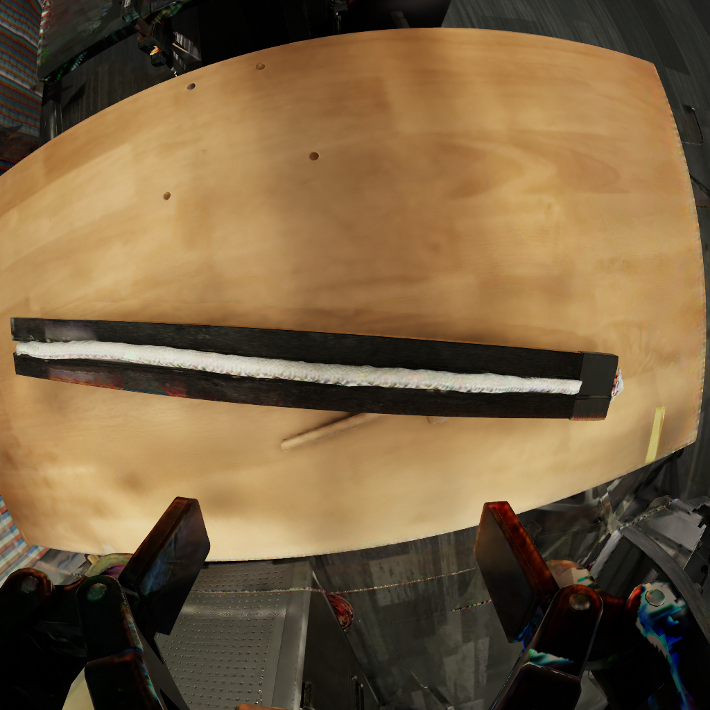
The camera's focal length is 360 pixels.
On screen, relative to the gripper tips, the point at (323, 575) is lower.
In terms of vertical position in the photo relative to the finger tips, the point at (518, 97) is further up.
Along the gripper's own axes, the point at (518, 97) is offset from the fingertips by 18.7 centimetres right, 27.9 centimetres up and 26.9 centimetres forward.
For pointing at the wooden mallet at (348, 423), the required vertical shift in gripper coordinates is down.
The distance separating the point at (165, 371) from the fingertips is 25.3 centimetres.
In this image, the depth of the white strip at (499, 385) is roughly 29.9 centimetres.
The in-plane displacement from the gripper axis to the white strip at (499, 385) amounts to 13.1 centimetres right and 2.4 centimetres down.
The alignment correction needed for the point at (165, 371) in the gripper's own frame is 16.7 centimetres left and 1.3 centimetres down.
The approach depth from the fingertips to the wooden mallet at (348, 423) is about 23.3 centimetres.
